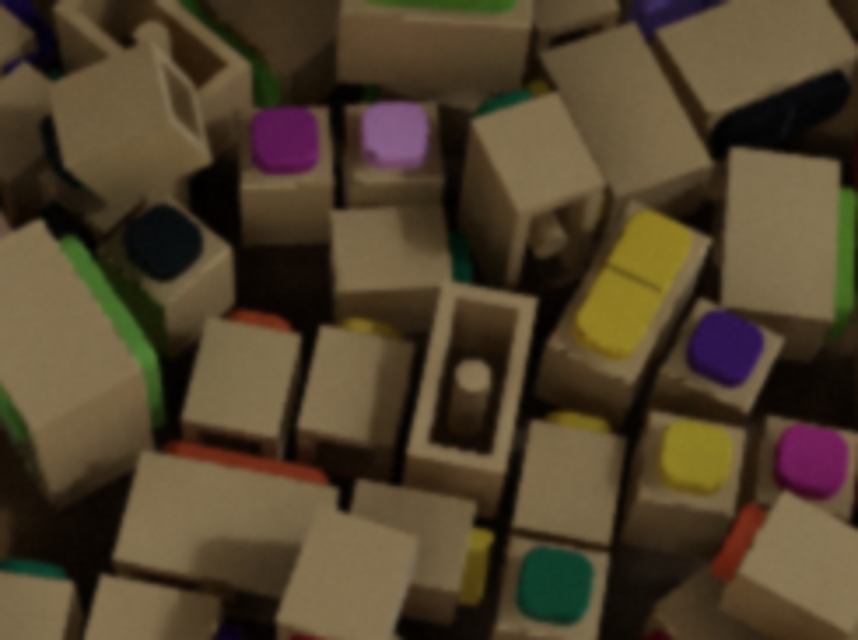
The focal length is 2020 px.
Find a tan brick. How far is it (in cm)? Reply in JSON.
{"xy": [807, 585], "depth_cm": 15.0}
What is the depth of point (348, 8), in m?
0.165
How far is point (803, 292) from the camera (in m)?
0.169
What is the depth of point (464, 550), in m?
0.157
